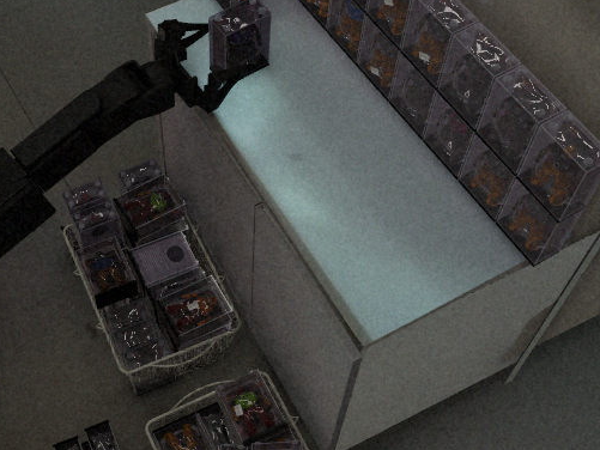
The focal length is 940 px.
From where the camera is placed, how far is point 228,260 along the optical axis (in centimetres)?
174.5

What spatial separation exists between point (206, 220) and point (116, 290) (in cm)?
21.6

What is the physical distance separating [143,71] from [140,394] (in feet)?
2.360

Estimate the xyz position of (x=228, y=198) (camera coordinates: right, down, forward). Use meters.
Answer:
(-0.121, -0.045, 1.567)

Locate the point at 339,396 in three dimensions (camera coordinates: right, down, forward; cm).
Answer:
(6.0, 26.4, 144.4)

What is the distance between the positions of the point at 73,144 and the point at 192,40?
270mm

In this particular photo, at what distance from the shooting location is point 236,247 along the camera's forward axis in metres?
1.648

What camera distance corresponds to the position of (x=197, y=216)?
1.832 m

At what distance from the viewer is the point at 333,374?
4.673 feet

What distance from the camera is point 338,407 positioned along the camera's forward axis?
1474 mm

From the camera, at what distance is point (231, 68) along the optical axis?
4.640 feet

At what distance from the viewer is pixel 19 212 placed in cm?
130.9

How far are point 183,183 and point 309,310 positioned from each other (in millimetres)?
525

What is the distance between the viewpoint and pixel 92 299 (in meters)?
1.758

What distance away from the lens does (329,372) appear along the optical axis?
4.721ft

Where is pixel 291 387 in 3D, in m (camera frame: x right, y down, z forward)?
(-0.016, 0.293, 1.694)
